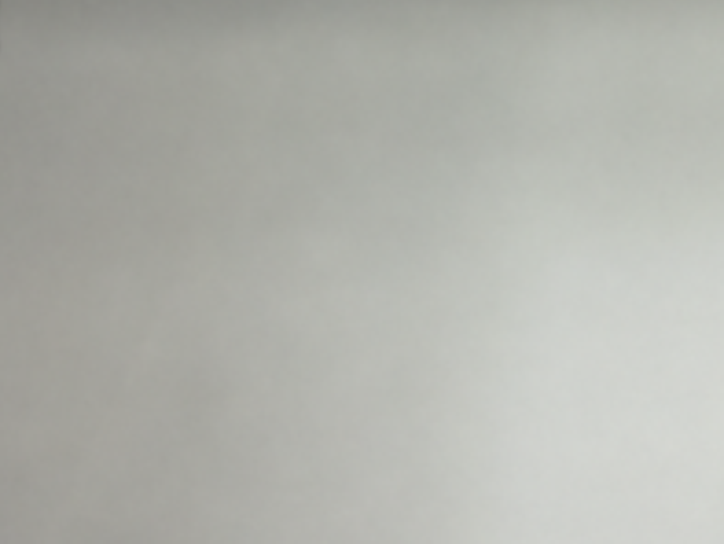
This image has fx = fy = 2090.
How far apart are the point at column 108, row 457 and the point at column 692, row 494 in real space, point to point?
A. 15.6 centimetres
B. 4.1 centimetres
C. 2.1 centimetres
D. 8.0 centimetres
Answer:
A
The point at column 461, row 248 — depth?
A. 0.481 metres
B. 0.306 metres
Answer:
A
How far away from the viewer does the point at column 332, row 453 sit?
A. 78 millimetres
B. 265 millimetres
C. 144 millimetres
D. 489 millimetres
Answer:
D
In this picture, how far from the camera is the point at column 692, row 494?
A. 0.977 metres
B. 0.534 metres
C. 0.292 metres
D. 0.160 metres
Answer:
B
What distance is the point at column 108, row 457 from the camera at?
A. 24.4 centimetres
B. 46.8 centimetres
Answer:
B
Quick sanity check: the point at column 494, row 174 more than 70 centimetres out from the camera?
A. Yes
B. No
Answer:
B
